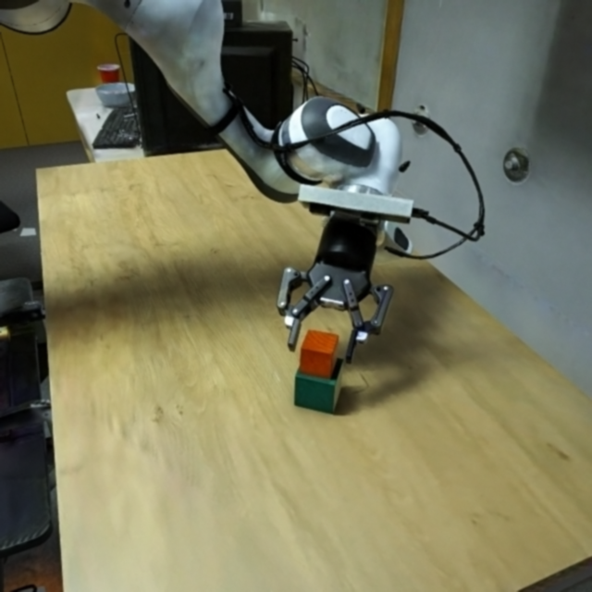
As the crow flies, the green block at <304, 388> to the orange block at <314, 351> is 6 centimeters.
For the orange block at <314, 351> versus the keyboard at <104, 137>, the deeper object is the keyboard.
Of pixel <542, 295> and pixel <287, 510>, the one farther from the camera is pixel <542, 295>.
